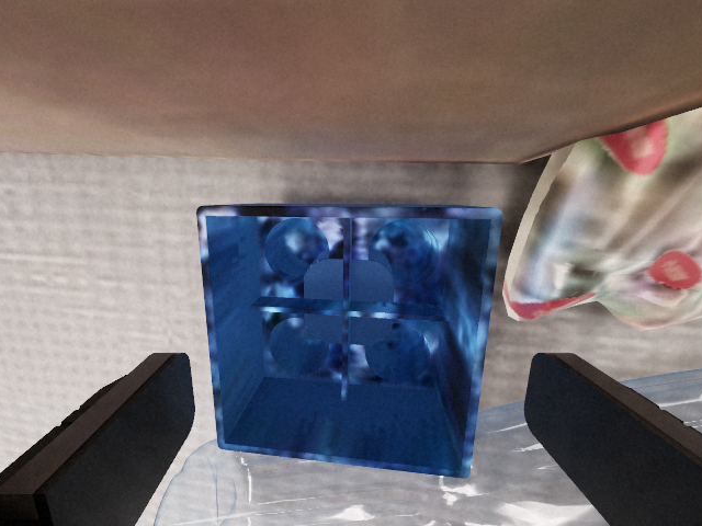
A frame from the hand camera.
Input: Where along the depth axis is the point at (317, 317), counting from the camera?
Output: Roughly 9.7cm
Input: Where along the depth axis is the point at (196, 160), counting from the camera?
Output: Roughly 11.2cm
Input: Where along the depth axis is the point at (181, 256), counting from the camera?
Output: Roughly 12.1cm
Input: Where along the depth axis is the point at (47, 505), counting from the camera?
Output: Roughly 3.4cm
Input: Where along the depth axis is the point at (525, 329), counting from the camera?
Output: Roughly 11.9cm
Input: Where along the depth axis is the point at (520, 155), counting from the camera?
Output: Roughly 8.9cm
